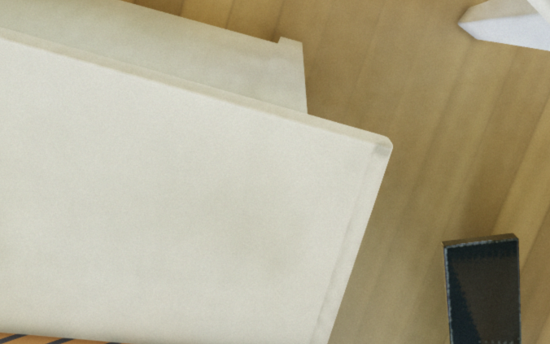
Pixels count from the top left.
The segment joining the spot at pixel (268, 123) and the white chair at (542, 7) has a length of 21.8 cm.
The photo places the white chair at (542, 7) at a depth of 36.9 cm.
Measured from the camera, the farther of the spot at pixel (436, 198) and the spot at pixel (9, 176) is the spot at pixel (436, 198).
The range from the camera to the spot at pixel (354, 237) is 22.7 cm.
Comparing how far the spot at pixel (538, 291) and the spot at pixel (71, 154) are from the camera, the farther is the spot at pixel (538, 291).
